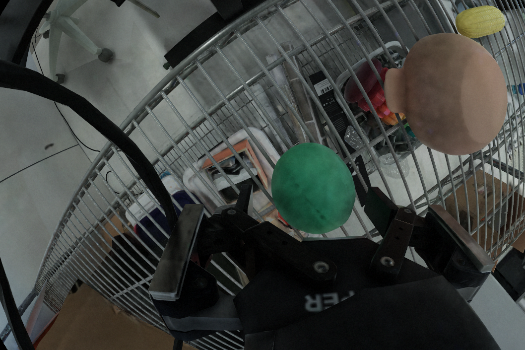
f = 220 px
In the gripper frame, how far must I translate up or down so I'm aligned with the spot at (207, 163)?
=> Move the gripper 3.9 inches down.
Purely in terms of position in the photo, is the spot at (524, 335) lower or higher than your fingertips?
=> The spot at (524, 335) is lower in the photo.
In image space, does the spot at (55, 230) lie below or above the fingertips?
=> In the camera image, the spot at (55, 230) is below the fingertips.
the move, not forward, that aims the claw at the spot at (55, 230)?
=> Approximately 14.5 inches left and 3.2 inches down.
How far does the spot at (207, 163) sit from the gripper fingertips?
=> Close to 17.5 inches.
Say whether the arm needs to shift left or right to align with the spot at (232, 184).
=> Left, judging by the image.
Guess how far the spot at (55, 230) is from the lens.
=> It's 8.3 inches away.
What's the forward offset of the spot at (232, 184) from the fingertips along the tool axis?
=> 1.0 inches ahead.
